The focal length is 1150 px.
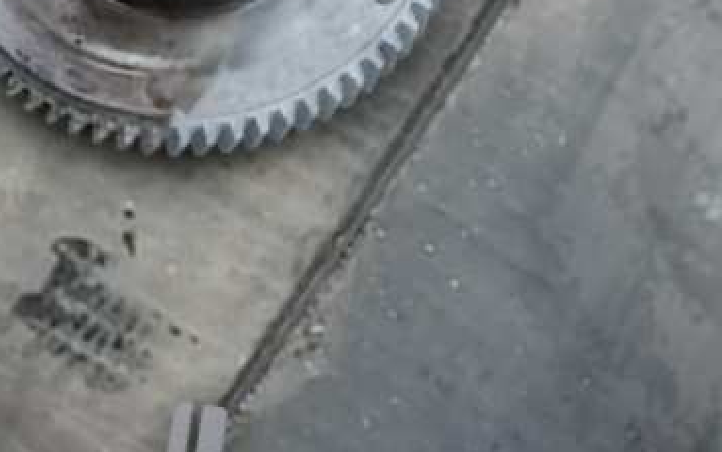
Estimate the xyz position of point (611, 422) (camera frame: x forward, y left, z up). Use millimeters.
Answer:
(240, -52, -41)

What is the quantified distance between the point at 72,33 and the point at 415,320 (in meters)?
0.094

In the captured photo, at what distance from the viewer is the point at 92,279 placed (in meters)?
0.249

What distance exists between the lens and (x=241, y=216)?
0.250 metres

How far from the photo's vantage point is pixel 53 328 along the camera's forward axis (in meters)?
0.247

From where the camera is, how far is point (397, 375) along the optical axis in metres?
0.243

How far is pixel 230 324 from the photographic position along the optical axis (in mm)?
246

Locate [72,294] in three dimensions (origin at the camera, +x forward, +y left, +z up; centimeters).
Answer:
(24.9, 6.1, -1.4)

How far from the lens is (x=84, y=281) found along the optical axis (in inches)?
9.80

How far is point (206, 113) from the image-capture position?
0.239 metres

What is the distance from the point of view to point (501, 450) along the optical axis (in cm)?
24.0

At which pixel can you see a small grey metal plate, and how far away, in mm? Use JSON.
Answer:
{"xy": [184, 414], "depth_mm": 241}
